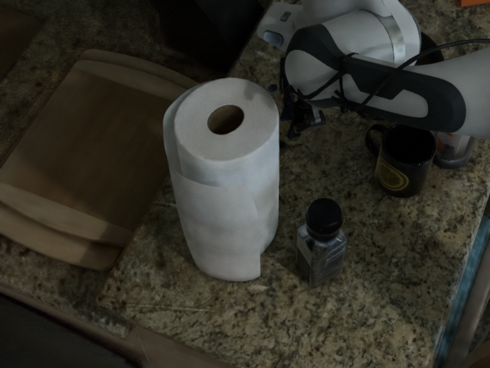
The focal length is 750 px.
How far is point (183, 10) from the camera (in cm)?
140.9
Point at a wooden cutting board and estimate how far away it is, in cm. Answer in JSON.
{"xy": [84, 248], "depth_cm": 130.1}
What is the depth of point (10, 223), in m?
1.333
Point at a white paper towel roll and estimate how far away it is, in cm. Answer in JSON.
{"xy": [230, 216], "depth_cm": 97.1}
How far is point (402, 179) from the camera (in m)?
1.169
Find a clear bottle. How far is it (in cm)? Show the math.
Pixel: (314, 259)
Opposite edges: (296, 252), (343, 260)
Size in the image = sqrt((343 - 296)^2 + (260 - 252)^2) = 48 px
Real size: about 7.2 cm
Depth = focal length * real size / size in the image = 750 * 7.2 / 48 = 112.5 cm
